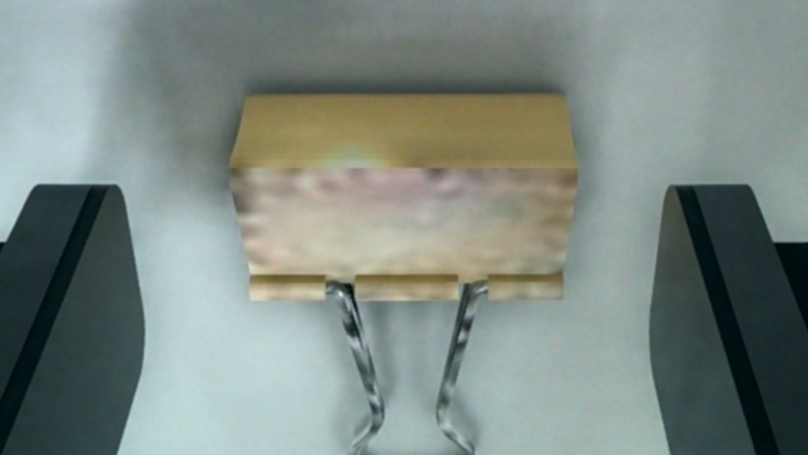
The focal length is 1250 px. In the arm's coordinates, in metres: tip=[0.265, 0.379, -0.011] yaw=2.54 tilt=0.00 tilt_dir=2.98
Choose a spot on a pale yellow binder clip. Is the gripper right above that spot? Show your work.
Pale yellow binder clip: at (422, 219)
Spot straight below the gripper: (396, 234)
Error right in the image ≈ 0.002 m
Error up in the image ≈ 0.002 m
Image right, in the arm's axes = (cos(yaw), sin(yaw)) = (cos(2.54), sin(2.54)) = (-0.824, 0.566)
Image up, in the arm's axes = (-sin(yaw), cos(yaw)) = (-0.566, -0.824)
Move = error right × image right + error up × image up = 0.002 × (-0.824, 0.566) + 0.002 × (-0.566, -0.824) = (-0.003, -0.001) m
Goal = tip + move = (0.265, 0.379) + (-0.003, -0.001) = (0.262, 0.378) m
Length of the move = √((-0.003)² + (-0.001)²) = 0.003 m
Lined up (within 0.02 m)? 0.003 < 0.02, so yes
